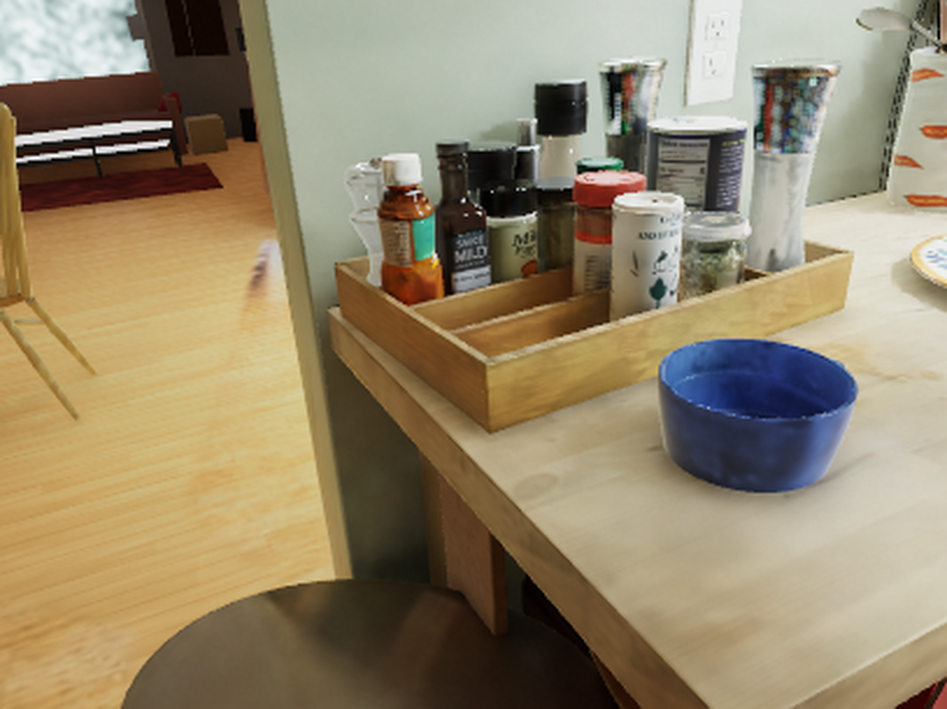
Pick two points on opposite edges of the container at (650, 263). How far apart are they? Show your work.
True size ≈ 4.7 cm
Opposite edges: (612, 257), (679, 258)
Size in the image = √((679 − 612)² + (258 − 257)²) = 67 px
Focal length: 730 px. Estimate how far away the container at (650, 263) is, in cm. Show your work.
Distance = focal length × true size / size in the image = 730 × 4.7 / 67 = 51.2 cm
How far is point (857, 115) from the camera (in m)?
0.92
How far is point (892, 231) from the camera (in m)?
0.82
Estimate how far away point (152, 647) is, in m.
1.56
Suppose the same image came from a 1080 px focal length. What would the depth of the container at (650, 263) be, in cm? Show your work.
Distance = focal length × true size / size in the image = 1080 × 4.7 / 67 = 75.8 cm
